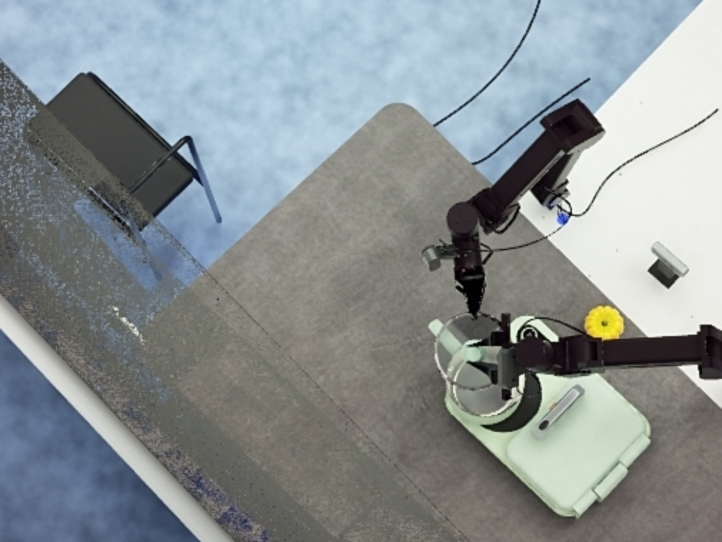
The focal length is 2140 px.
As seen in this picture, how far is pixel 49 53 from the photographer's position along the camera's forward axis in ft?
17.938

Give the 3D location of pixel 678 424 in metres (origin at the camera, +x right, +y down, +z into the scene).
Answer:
(0.655, 0.316, 4.404)

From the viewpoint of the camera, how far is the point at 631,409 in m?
4.329

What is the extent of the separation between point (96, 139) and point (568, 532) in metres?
1.496

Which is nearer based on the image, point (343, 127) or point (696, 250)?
point (696, 250)

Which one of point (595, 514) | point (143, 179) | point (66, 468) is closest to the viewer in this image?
point (595, 514)

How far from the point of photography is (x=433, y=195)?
4.545 meters

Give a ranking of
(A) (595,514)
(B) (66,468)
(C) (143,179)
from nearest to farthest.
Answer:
(A) (595,514) → (C) (143,179) → (B) (66,468)

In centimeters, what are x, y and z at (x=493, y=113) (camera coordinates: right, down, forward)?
(33.5, -39.6, 538.5)

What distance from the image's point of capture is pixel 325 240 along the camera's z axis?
14.859 feet

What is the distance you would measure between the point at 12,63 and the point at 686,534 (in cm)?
218.8

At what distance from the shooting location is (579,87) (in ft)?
17.695

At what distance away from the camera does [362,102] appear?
5.405 meters

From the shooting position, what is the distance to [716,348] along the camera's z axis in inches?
160.05

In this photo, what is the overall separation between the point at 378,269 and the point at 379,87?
1014 mm

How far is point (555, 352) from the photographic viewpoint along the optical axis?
13.279 feet

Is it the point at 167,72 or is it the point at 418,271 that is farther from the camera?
the point at 167,72

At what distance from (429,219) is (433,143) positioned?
0.168m

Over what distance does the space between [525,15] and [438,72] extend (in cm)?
27.0

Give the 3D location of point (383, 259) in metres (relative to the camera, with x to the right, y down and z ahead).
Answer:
(0.048, -0.024, 4.514)

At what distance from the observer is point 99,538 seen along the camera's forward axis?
5.153 m

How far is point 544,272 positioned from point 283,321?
0.556 meters

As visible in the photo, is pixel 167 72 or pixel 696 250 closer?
pixel 696 250
